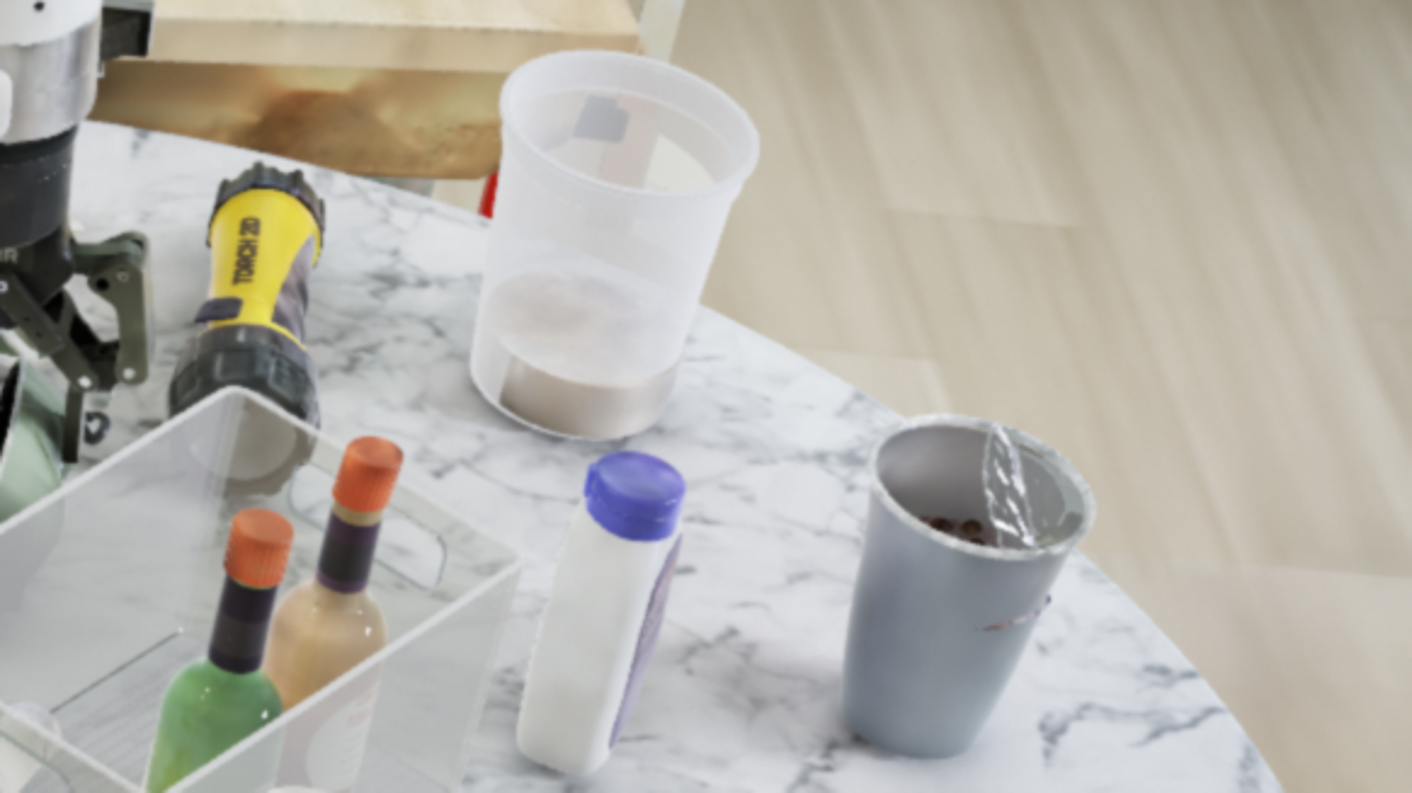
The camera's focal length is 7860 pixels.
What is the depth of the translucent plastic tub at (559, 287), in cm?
348.2
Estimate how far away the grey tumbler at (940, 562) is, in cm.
332.9
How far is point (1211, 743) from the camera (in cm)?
335.3
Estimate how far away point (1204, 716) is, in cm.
336.9
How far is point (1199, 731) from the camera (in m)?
3.359
